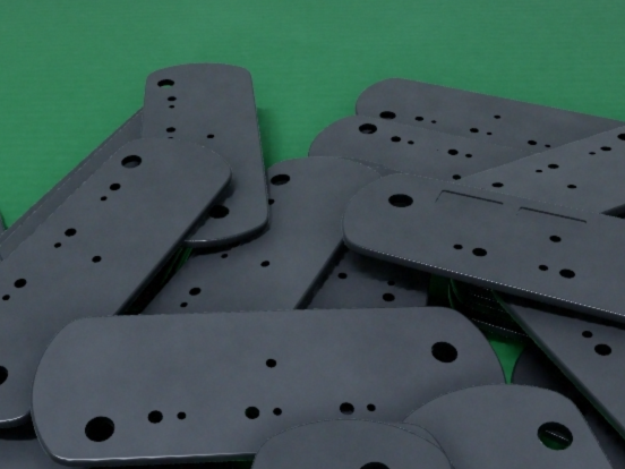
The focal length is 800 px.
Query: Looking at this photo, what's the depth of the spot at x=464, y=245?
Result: ~16.2 centimeters
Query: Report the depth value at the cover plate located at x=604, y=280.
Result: ~15.2 centimeters
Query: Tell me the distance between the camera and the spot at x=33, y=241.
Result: ~17.0 centimeters
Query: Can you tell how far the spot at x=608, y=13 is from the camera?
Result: ~31.6 centimeters
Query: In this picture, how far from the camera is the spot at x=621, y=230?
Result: ~16.5 centimeters
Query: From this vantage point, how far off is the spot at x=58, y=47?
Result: ~29.2 centimeters
